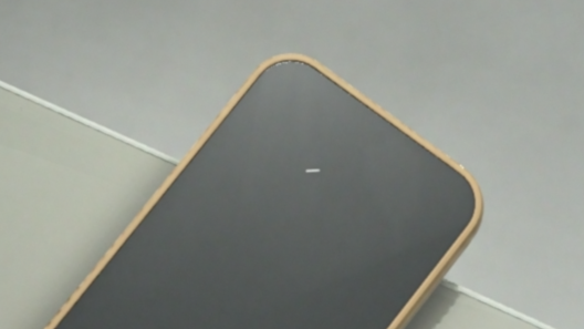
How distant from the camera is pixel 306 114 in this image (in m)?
0.915

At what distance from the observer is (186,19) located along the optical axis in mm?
1730

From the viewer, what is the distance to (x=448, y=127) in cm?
171.2

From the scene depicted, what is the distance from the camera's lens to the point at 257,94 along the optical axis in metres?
0.917

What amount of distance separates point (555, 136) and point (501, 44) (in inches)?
2.20

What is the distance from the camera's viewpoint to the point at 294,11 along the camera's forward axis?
1.731m

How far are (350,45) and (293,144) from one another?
0.815 m

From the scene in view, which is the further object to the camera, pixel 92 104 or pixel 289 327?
pixel 92 104

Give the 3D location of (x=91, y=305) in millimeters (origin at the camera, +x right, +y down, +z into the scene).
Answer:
(-53, 37, 900)

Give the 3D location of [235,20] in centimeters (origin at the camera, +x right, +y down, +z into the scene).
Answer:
(-2.9, -7.4, 173.0)

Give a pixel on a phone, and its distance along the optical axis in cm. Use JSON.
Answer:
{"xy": [321, 280], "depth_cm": 90.1}

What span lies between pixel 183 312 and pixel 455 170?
0.272ft

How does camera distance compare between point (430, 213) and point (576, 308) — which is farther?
point (576, 308)

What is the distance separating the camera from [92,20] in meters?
1.731

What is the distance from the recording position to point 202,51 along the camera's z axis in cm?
172.5

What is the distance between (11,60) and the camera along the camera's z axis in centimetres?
172.5

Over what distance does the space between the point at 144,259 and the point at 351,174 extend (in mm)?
60
